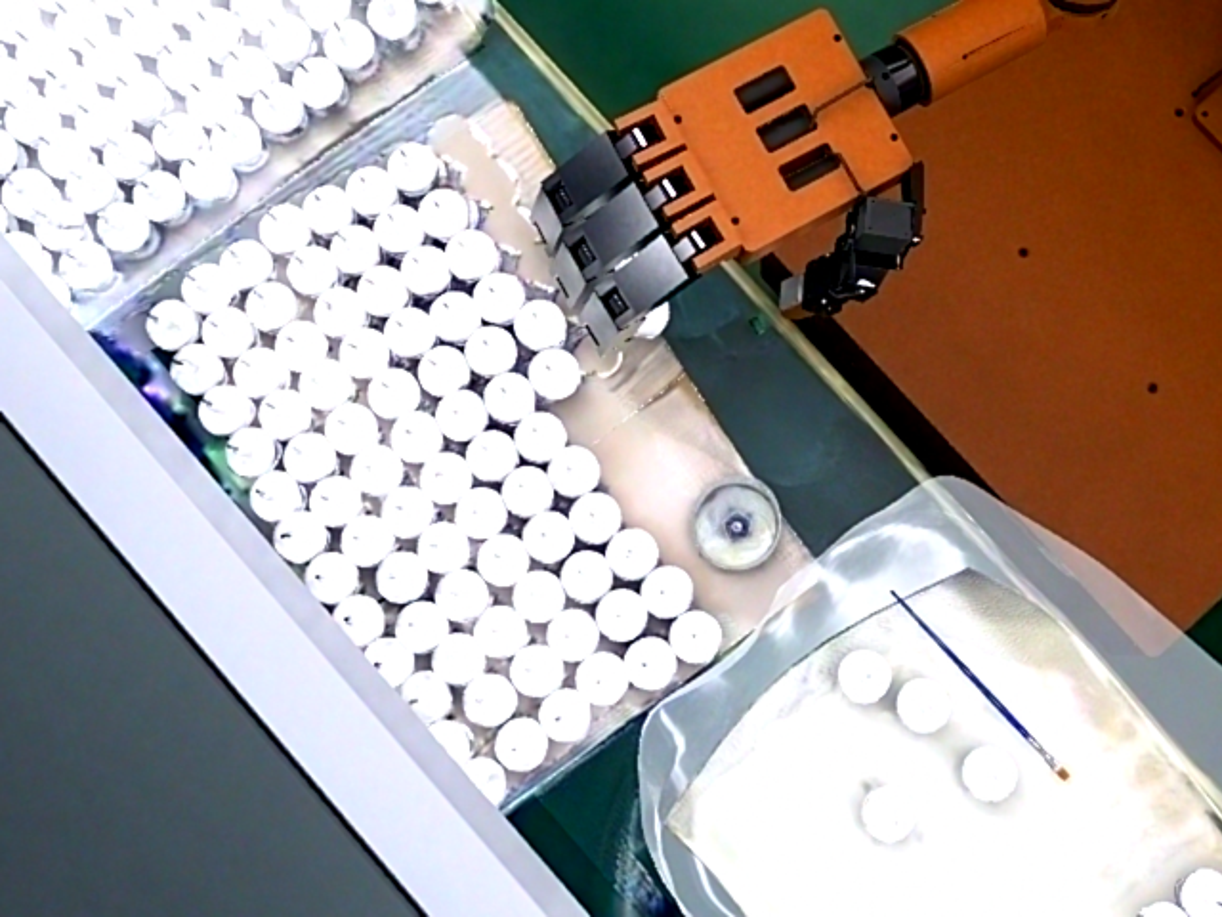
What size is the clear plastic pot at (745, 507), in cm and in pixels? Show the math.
Actual size ≈ 6.5 cm
Edge pixels: (736, 476), (736, 568)
Size in pixels = 568 - 476 = 92 px
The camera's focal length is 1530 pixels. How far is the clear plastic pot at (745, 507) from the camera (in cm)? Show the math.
Distance = focal length × actual size / size in pixels = 1530 × 6.5 / 92 = 108.1 cm
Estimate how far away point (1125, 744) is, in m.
1.064
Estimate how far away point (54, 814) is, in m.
0.658
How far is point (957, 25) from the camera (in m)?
0.967
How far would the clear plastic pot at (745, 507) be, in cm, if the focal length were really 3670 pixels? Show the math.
Distance = focal length × actual size / size in pixels = 3670 × 6.5 / 92 = 259.3 cm
